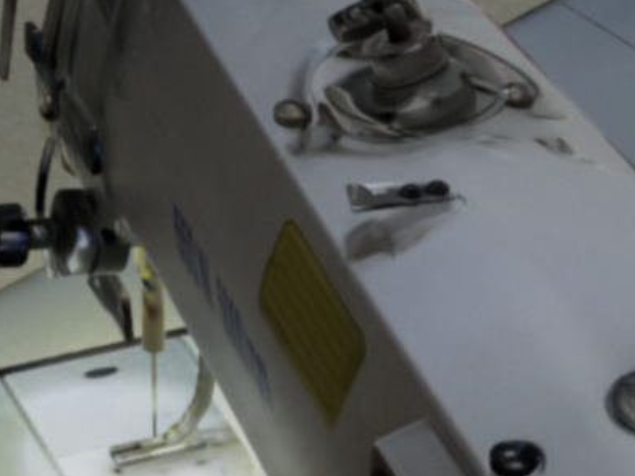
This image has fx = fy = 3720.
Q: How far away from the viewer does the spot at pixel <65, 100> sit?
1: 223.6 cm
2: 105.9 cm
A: 2
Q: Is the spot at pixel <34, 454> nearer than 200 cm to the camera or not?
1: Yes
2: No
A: 1
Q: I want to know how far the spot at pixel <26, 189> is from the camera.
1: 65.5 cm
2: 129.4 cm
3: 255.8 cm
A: 2
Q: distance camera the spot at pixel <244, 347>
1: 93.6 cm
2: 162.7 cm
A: 1
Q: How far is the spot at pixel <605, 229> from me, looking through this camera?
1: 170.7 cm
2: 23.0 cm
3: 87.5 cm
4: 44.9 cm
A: 3
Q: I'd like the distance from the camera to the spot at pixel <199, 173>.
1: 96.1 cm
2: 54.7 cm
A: 1
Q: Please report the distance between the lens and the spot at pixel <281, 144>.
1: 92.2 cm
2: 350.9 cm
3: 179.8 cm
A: 1
